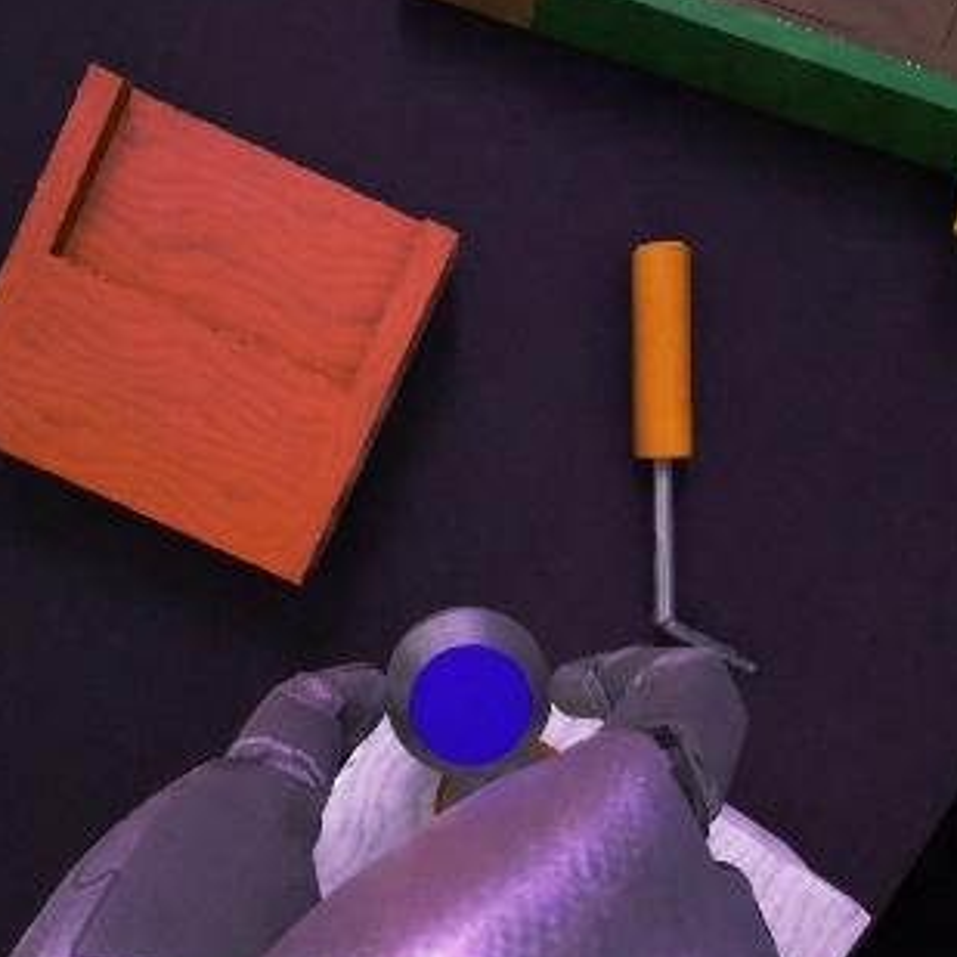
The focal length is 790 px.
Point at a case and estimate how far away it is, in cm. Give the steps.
Position in the image: (295, 305)
Opposite edges: (13, 241), (386, 411)
Size in pixels = sqrt((386 - 13)^2 + (411 - 241)^2) = 410 px
Real size: about 13.4 cm
Depth = focal length * real size / size in pixels = 790 * 13.4 / 410 = 25.8 cm
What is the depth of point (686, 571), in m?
0.308
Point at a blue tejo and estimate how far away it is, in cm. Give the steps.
Position in the image: (493, 695)
Opposite edges: (469, 607), (469, 777)
Size in pixels = 777 - 607 = 170 px
Real size: about 4.3 cm
Depth = focal length * real size / size in pixels = 790 * 4.3 / 170 = 20.0 cm
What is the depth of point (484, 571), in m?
0.308
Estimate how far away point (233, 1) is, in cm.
30.0
